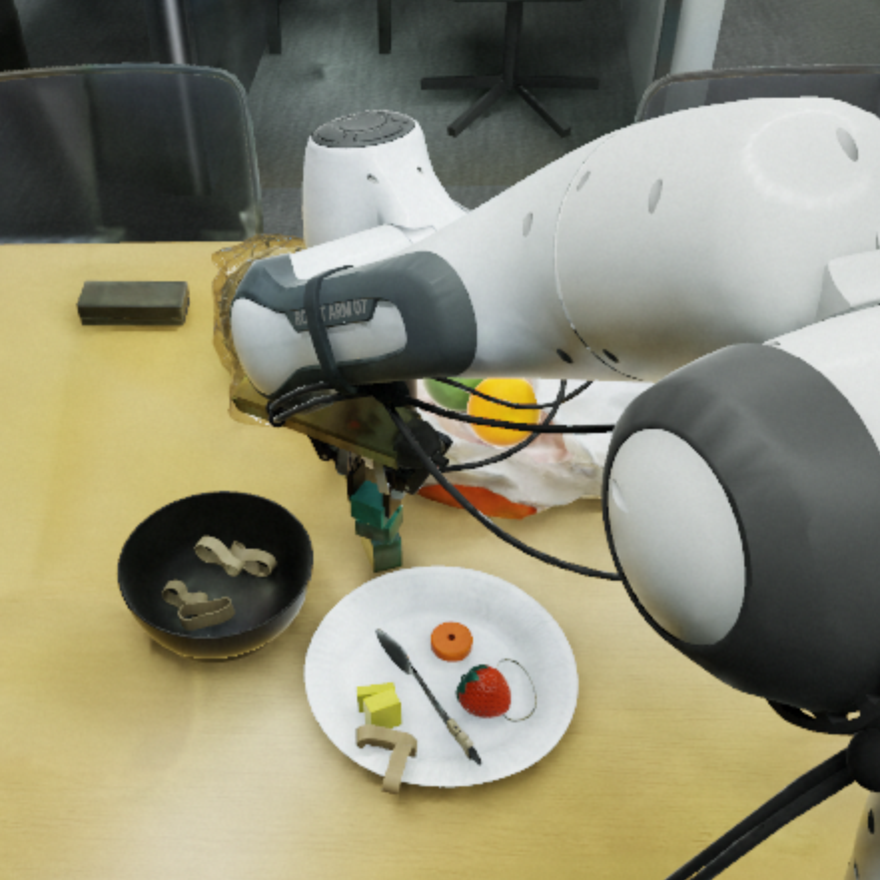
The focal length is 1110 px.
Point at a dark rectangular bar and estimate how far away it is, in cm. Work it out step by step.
Position in the image: (106, 296)
Opposite edges: (75, 304), (189, 304)
Apparent size = 189 - 75 = 114 px
Real size ≈ 13.3 cm
Distance = focal length × real size / apparent size = 1110 × 13.3 / 114 = 129.5 cm
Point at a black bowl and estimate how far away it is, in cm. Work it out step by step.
Position in the image: (160, 549)
Opposite edges: (118, 576), (310, 576)
Apparent size = 310 - 118 = 192 px
Real size ≈ 16.8 cm
Distance = focal length × real size / apparent size = 1110 × 16.8 / 192 = 97.1 cm
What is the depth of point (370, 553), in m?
1.023
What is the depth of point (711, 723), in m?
0.897
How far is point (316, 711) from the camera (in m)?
0.904
